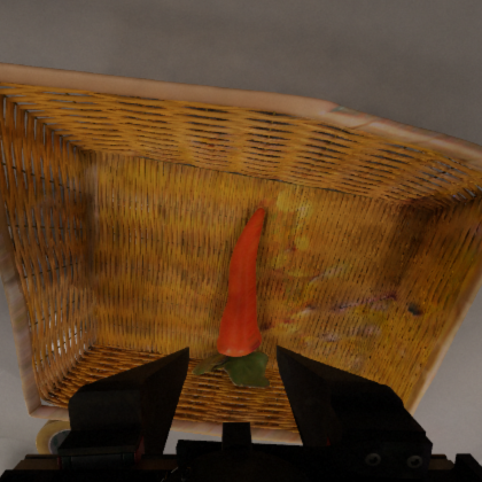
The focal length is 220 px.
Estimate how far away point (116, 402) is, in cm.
8.8
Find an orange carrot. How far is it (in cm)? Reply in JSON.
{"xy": [235, 358], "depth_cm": 24.4}
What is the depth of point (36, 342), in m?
0.211
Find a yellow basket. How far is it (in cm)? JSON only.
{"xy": [181, 223], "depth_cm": 22.4}
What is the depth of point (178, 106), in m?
0.146
